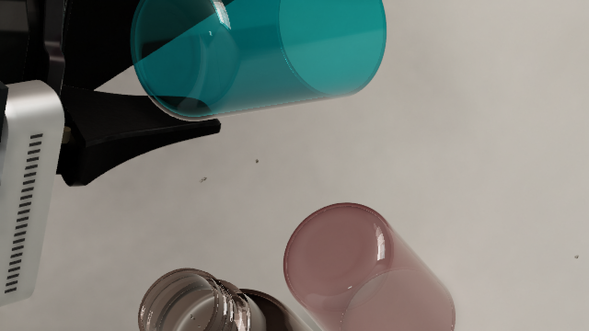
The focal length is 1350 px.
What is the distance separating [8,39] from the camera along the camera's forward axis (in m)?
0.505

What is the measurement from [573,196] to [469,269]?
72 millimetres

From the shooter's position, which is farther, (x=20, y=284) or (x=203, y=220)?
(x=203, y=220)

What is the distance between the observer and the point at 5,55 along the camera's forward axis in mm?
508

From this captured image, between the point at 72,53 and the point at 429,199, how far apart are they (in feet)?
1.935

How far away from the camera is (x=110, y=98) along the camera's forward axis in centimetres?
59.2

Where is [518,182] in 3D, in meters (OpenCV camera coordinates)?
(0.130, 0.010, 0.789)

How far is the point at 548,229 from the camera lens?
0.767 m

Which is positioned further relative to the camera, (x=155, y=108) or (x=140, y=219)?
(x=140, y=219)

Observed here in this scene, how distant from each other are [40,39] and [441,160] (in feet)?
1.162

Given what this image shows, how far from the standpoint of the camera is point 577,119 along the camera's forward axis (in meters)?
0.793

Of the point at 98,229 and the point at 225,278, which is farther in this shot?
the point at 98,229

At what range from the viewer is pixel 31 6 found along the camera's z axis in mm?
520

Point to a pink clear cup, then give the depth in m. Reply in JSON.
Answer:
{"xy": [368, 280], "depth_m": 0.681}

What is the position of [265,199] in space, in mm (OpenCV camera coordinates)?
(-18, 21, 855)

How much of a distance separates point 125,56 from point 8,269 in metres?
0.844

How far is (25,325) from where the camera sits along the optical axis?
88.3cm

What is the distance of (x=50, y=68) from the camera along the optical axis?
0.511m
